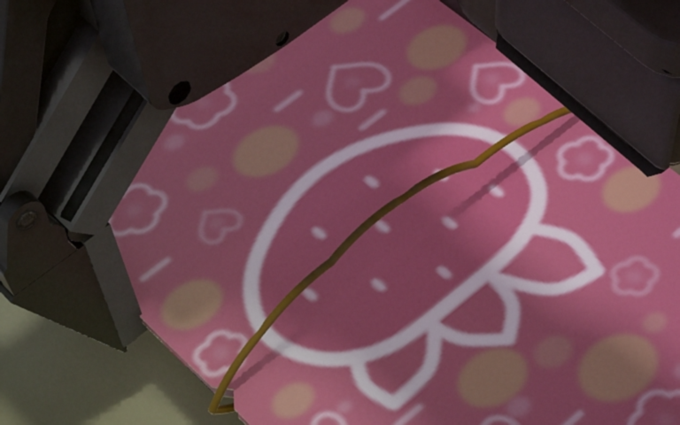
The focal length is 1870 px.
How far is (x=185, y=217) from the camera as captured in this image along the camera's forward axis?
383mm

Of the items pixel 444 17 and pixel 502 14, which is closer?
pixel 502 14

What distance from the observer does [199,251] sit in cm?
37.7

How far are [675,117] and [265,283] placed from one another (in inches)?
6.41

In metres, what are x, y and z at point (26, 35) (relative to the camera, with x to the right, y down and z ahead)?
(-0.052, -0.029, 0.309)

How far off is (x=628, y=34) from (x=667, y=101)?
0.40 inches

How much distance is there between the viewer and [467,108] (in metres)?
0.391

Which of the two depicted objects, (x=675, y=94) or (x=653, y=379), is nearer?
(x=675, y=94)

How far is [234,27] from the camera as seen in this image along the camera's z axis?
314 mm

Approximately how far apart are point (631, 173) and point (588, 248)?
2.0 centimetres

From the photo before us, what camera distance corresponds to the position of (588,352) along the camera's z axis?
353 mm

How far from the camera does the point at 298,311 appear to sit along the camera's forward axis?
1.200ft

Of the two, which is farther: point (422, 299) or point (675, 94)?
point (422, 299)

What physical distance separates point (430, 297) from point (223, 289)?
41mm

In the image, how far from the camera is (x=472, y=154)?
38.4cm

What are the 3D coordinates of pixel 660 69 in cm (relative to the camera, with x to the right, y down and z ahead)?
(3.6, -1.6, 21.3)

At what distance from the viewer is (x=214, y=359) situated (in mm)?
361

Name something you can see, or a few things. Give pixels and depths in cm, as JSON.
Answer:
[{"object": "thin brown-orange cord", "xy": [418, 188], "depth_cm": 35.8}]
